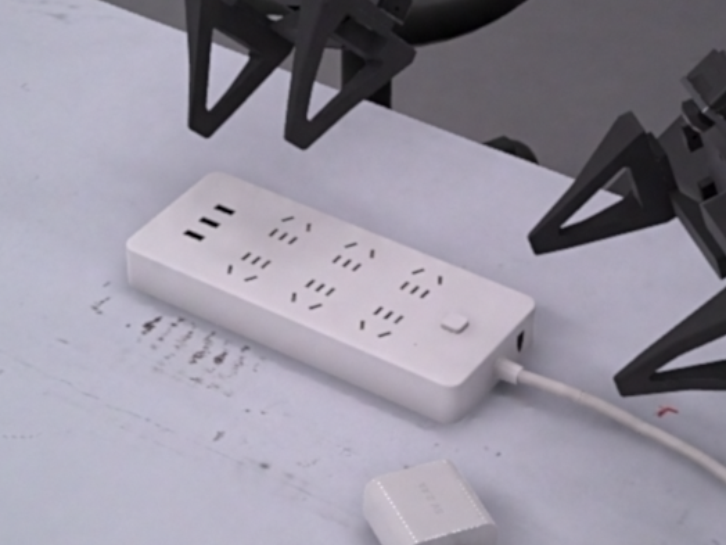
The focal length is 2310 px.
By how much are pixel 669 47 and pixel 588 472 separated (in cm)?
150.9

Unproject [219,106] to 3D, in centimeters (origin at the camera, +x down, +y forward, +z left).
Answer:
(-9.3, 128.9, 8.0)

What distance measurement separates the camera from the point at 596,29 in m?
2.628

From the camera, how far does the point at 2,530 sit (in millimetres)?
1117

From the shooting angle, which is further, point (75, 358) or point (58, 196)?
point (58, 196)

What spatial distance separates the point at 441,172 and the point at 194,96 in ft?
0.528

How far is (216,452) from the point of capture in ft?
3.809

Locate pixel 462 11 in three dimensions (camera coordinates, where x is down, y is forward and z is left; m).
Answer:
(-0.216, 1.912, -0.082)

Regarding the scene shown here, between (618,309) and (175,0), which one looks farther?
(175,0)

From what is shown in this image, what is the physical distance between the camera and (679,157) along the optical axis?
200.6 cm

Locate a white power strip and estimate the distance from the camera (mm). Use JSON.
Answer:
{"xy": [432, 308], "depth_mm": 1210}

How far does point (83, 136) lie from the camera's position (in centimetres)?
137.8

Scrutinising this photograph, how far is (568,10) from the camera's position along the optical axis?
8.730 ft

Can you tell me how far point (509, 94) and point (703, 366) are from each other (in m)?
1.474

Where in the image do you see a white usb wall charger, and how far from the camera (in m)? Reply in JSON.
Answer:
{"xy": [426, 501], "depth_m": 1.093}

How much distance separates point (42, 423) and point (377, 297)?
187mm

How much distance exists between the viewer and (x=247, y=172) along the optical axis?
135.0 cm

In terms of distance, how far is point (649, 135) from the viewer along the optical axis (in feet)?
3.726

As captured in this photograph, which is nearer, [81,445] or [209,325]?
[81,445]
